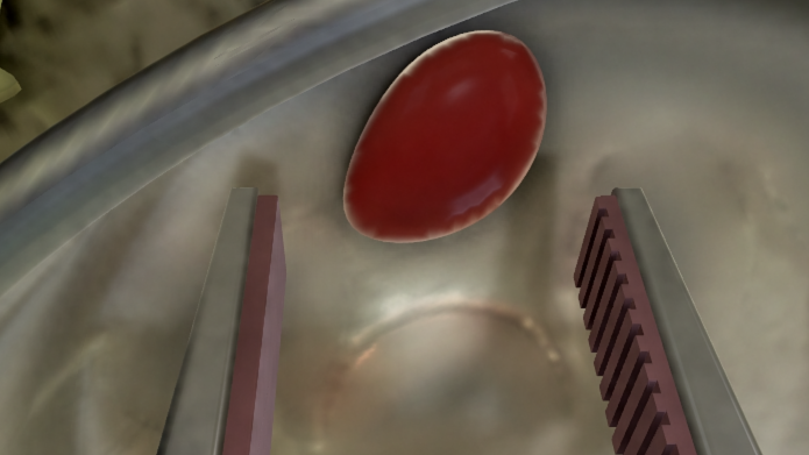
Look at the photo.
**Question:** Verify: TCP axis passes within 0.031 m of pixel (517, 96). Reply YES or NO.
**Answer:** YES

**Question:** Must the end effector translate rightward to align with pixel (779, 93)? Reply YES or NO.
**Answer:** YES

**Question:** Which direction and how far sideways to align the fingertips with pixel (780, 377)?
**Answer:** right by 0.080 m

**Question:** 0.02 m forward along the gripper axis — would that still leave it short of pixel (779, 93)? Reply YES or NO.
**Answer:** YES

**Question:** What distance is pixel (780, 377) from the camera at?
**Answer:** about 0.176 m

**Question:** Find the distance between pixel (517, 96) and the camera.
**Answer:** about 0.144 m

